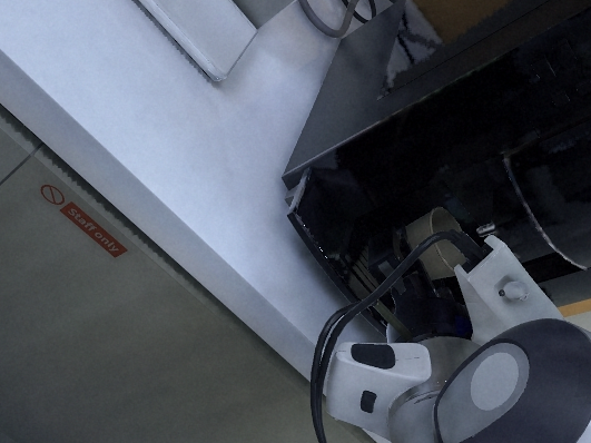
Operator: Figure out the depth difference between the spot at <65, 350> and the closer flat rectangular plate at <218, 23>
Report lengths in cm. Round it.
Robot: 13 centimeters
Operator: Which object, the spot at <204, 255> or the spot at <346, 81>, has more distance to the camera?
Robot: The spot at <346, 81>
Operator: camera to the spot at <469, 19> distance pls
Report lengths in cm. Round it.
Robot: 54 centimeters
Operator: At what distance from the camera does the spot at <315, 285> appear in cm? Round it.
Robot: 58 centimeters
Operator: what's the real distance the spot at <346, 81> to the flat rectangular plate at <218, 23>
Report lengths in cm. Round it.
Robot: 16 centimeters
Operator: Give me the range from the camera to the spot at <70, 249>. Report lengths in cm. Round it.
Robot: 56 centimeters
